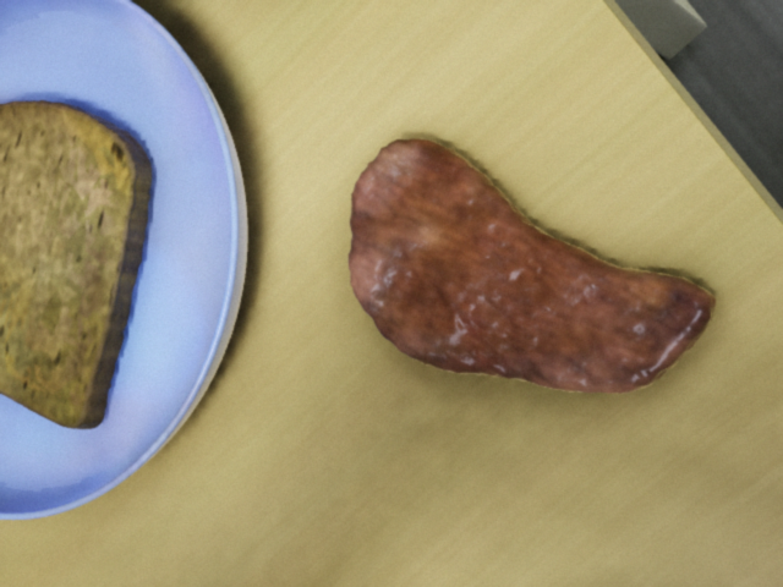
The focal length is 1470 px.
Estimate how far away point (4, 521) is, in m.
0.605
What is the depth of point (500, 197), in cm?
49.6
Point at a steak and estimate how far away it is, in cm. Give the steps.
Pixel: (469, 287)
Edges: (466, 374), (544, 232)
Size in the image = sqrt((544 - 466)**2 + (374 - 232)**2) = 162 px
Actual size ~ 5.5 cm
Distance = focal length * actual size / size in the image = 1470 * 5.5 / 162 = 49.9 cm
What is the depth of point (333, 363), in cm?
53.6
